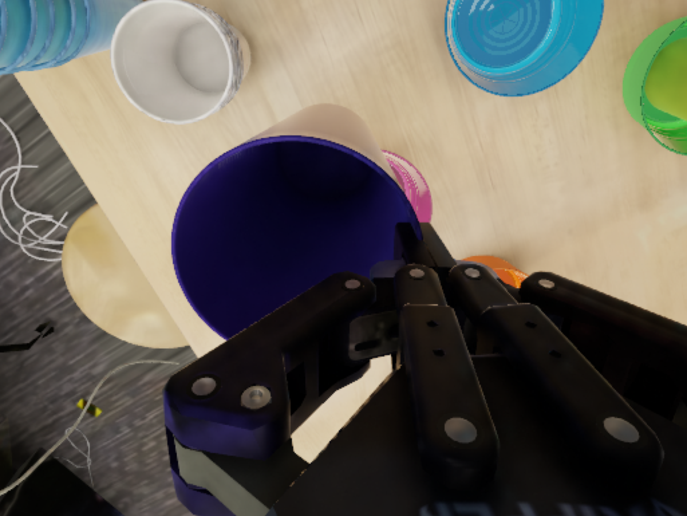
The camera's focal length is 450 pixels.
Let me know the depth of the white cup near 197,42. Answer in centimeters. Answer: Estimated at 34.9 cm.
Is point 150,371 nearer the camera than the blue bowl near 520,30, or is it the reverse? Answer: That would be the blue bowl near 520,30.
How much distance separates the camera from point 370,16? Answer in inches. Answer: 14.6 in or so.
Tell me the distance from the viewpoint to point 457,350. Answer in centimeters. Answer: 8.9 cm from the camera.
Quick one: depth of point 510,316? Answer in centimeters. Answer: The camera is 10.0 cm from point 510,316.
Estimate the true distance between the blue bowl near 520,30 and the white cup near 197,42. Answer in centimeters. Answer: Around 27.3 cm, point to point.
